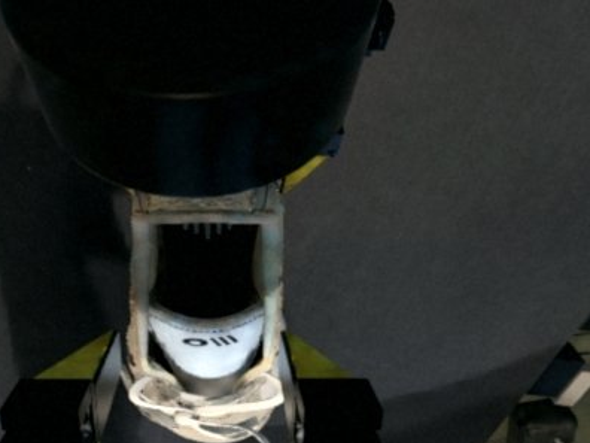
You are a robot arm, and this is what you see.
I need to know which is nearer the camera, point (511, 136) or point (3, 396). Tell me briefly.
Comparing point (511, 136) with point (3, 396), the nearer to the camera is point (511, 136).
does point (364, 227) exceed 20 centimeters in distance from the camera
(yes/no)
Yes.
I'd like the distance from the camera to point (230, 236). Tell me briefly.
The range from the camera to point (230, 236) is 28.6 centimeters.
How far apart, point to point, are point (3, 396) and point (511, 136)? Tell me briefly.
The direct distance between point (3, 396) and point (511, 136) works out to 45.1 centimeters.
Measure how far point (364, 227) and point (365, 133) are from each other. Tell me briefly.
The real-world distance between point (364, 227) and point (365, 133) is approximately 7.0 centimeters.
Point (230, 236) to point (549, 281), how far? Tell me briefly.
The straight-line distance between point (230, 236) and point (549, 281) is 25.2 centimeters.
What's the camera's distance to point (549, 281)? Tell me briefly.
In camera coordinates, point (549, 281) has a depth of 38.8 centimeters.
